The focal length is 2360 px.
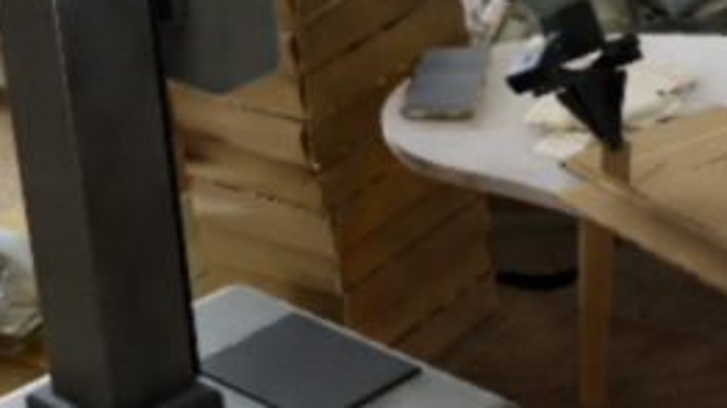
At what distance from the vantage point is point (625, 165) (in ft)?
7.428

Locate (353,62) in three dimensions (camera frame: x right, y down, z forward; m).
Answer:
(-0.011, -0.157, 2.628)

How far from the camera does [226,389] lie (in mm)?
2466

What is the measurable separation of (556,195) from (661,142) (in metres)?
0.148

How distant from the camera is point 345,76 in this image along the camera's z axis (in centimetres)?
262.0

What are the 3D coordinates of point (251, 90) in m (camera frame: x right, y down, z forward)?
(-0.124, -0.126, 2.618)

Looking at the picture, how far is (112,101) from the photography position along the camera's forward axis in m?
2.138

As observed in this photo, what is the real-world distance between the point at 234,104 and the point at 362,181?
0.564 ft

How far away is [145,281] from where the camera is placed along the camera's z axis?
2227mm

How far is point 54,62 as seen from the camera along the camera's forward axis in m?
2.101

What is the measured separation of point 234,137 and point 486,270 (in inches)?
17.60

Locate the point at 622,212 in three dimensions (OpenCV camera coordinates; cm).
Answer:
(24.5, 0.8, 222.5)

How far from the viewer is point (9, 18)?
2.128m

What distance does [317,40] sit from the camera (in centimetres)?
256.8

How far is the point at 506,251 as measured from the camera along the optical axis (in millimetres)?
2996
